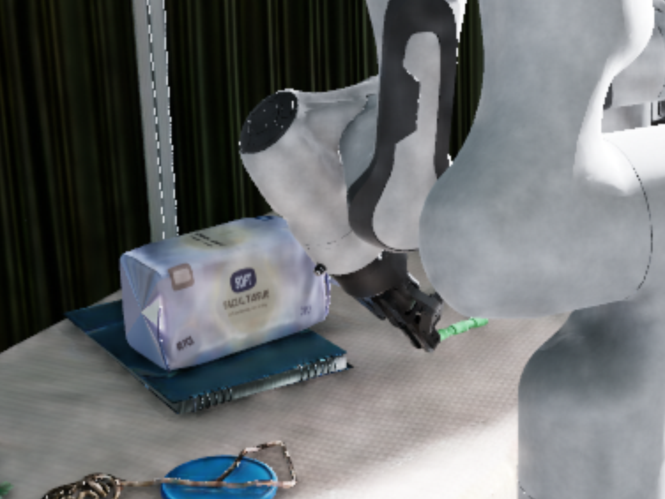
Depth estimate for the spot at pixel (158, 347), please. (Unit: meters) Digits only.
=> 1.61
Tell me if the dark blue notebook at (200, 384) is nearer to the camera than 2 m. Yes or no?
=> Yes
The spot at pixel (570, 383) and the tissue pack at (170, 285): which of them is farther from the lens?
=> tissue pack at (170, 285)
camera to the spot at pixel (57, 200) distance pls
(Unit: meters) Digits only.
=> 2.07
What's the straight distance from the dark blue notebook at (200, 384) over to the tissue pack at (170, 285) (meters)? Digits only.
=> 0.11
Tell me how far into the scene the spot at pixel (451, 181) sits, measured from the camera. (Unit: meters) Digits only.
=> 0.97
